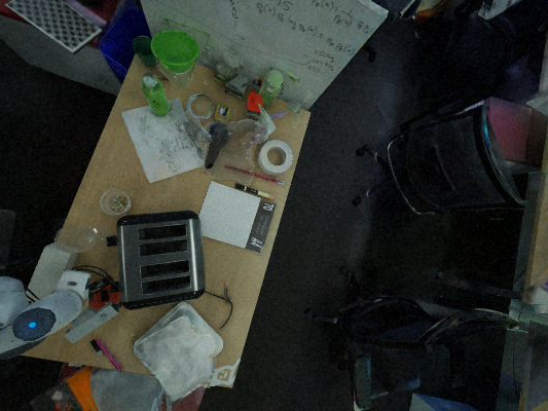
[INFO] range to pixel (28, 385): 1.48 metres.
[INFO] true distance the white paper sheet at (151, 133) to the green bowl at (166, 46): 0.30 metres.
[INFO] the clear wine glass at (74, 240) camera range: 0.83 metres.
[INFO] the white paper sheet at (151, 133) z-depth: 1.02 metres.
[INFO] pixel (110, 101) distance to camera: 1.69 metres.
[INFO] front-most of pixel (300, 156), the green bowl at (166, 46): The green bowl at (166, 46).
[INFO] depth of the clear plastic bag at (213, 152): 1.03 metres.
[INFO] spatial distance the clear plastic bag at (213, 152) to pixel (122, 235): 0.43 metres.
